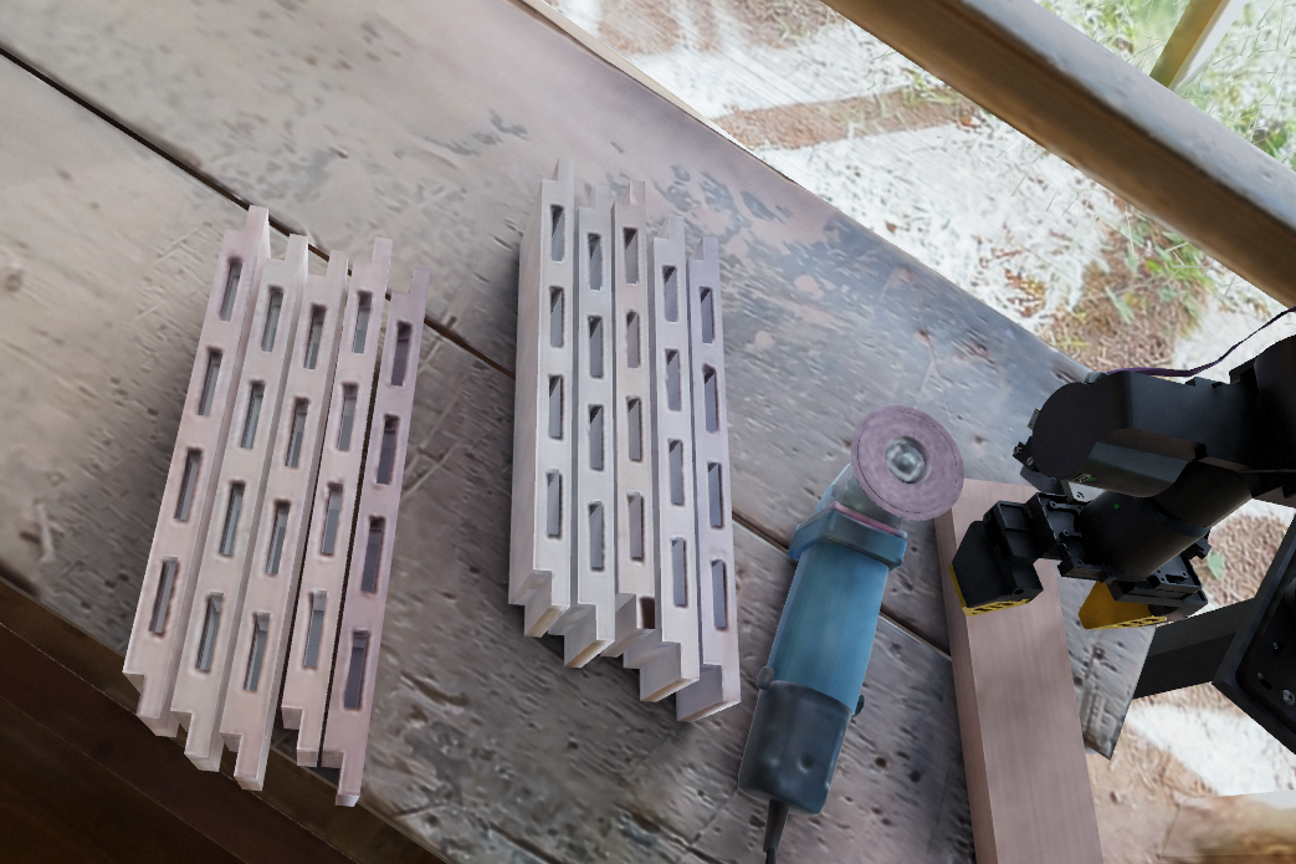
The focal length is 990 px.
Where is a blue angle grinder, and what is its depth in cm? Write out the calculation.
Position in the image: (844, 553)
Endpoints: (753, 797), (921, 411)
Span in the image = √((921 − 753)² + (797 − 411)²) = 421 px
Actual span ≈ 28.3 cm
Distance from the camera = focal length × actual span ÷ span in the image = 990 × 28.3 ÷ 421 = 66.5 cm
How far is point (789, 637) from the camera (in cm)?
65.5
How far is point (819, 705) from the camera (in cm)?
62.8
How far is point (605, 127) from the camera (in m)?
0.836
